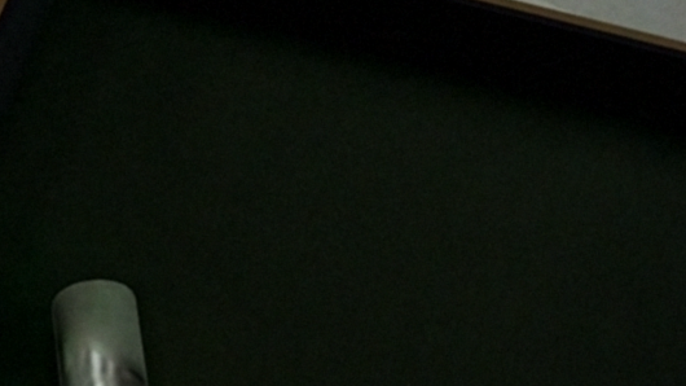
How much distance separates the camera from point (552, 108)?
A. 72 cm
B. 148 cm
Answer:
A
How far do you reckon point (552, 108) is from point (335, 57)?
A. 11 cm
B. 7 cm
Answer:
A
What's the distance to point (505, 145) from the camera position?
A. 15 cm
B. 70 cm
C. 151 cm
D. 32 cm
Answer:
B
